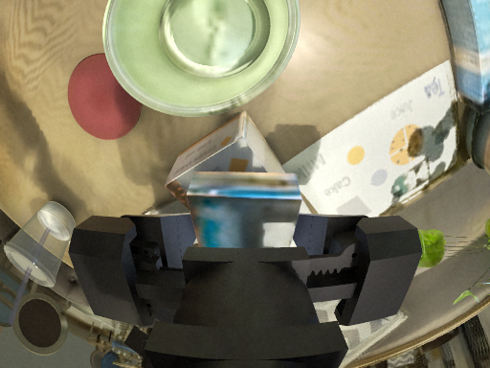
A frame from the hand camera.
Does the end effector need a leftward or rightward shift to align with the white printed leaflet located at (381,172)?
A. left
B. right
B

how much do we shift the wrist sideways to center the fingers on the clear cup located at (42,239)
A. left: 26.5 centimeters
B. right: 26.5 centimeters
A

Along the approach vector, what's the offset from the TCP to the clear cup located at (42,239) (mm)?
8 millimeters.

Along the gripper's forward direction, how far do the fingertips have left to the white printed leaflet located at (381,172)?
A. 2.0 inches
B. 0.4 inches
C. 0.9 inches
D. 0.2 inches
A

